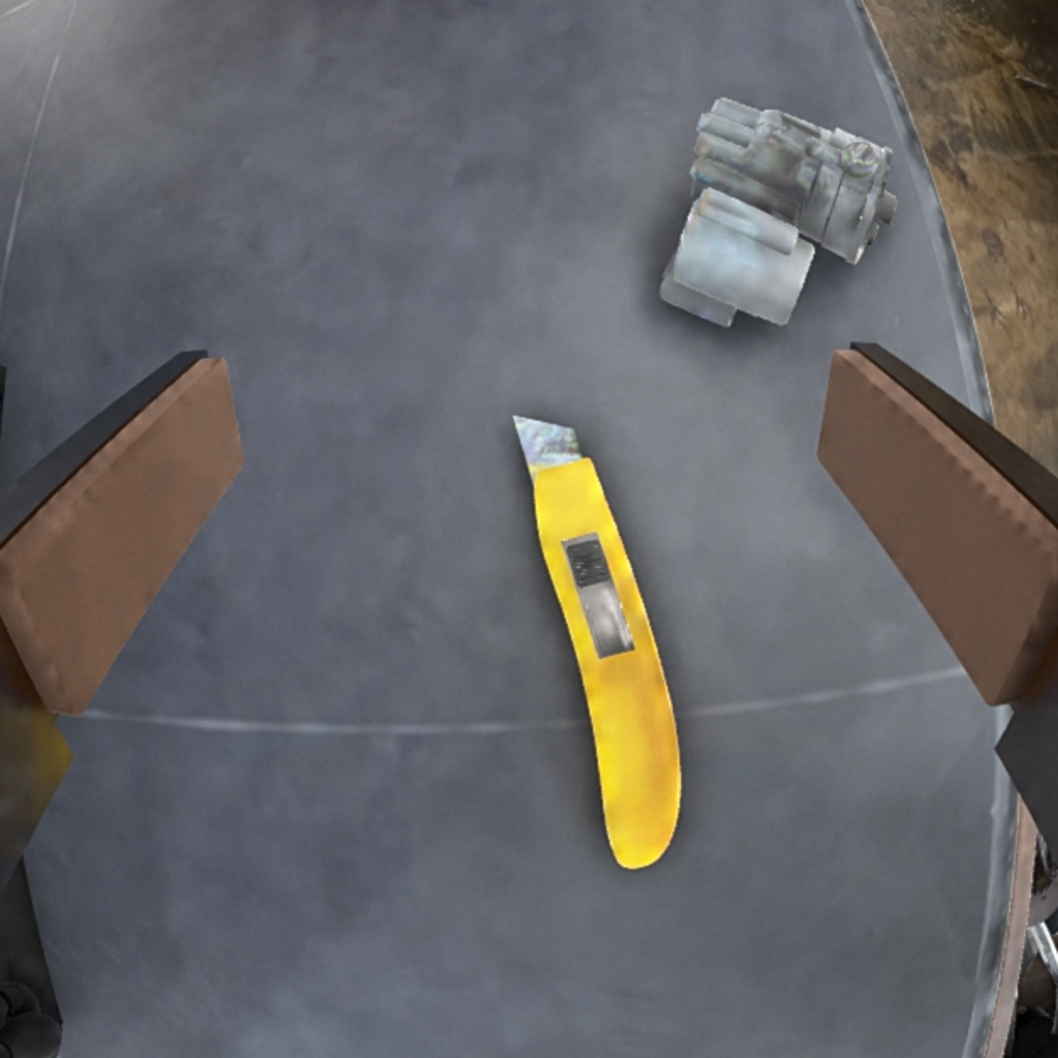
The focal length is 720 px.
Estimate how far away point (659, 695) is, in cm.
20.3
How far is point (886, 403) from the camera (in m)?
0.068
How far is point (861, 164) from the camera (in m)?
0.184
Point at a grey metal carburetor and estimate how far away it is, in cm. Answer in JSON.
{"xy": [791, 176], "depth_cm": 19.8}
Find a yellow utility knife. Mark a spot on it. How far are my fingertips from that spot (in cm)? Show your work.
Where the fingertips would meet: pixel (531, 404), depth ~ 8.6 cm
Yellow utility knife: pixel (597, 573), depth ~ 20.9 cm
Ahead = object depth - fingertip depth = 20.9 - 8.6 = 12.3 cm
Right of the fingertips ~ 2.6 cm
Down from the fingertips ~ 4.2 cm
Total distance = sqrt(ahead**2 + right**2 + down**2) = sqrt(12.3**2 + 2.6**2 + 4.2**2) = 13.3 cm
